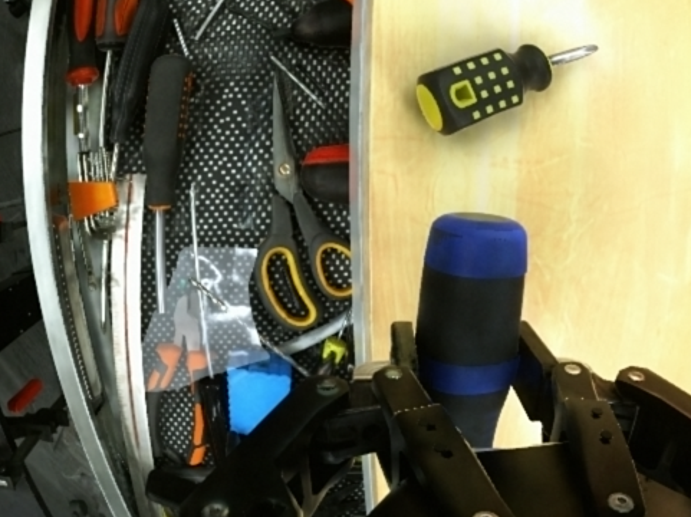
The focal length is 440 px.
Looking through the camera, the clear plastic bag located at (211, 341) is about 295 millimeters away.
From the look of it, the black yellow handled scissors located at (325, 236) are 312 millimeters from the camera.
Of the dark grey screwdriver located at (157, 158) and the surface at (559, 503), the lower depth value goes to the surface at (559, 503).
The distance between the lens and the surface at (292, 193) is 305 millimeters.
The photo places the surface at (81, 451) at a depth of 1112 millimeters.
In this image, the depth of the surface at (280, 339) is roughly 334 millimeters.
